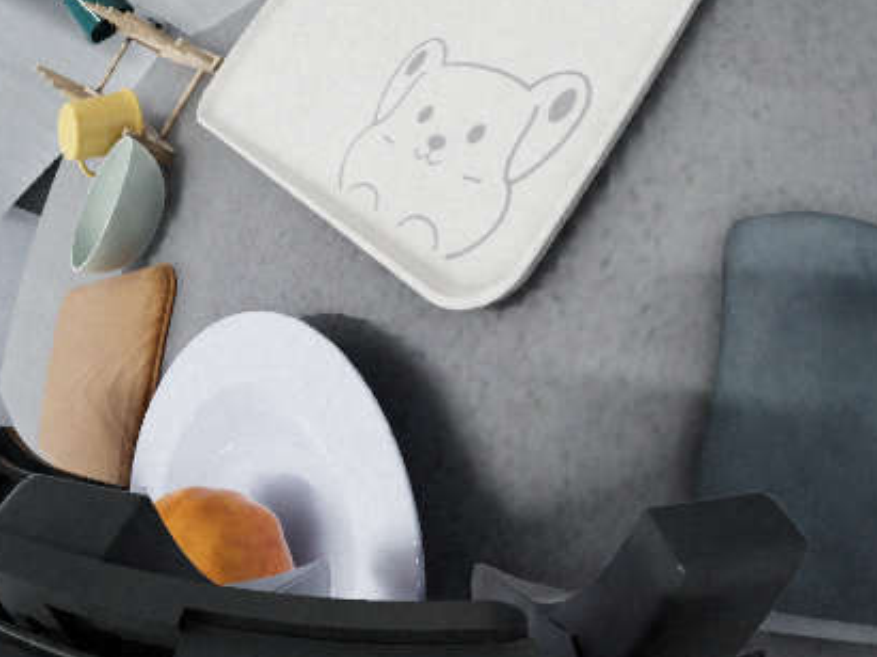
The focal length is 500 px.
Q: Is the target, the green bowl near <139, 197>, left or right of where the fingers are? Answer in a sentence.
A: Relative to the end effector, the green bowl near <139, 197> falls on the left.
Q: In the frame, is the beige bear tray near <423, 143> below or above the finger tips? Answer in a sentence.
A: In the frame, the beige bear tray near <423, 143> is above the finger tips.
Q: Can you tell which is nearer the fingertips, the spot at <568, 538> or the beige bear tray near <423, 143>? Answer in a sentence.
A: Weighing the spot at <568, 538> against the beige bear tray near <423, 143>, the one closer to the hand is the spot at <568, 538>.
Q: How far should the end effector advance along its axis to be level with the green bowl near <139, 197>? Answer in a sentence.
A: Counting only the direction the gripper points, the green bowl near <139, 197> is ahead of the jaw tips by 11.0in.
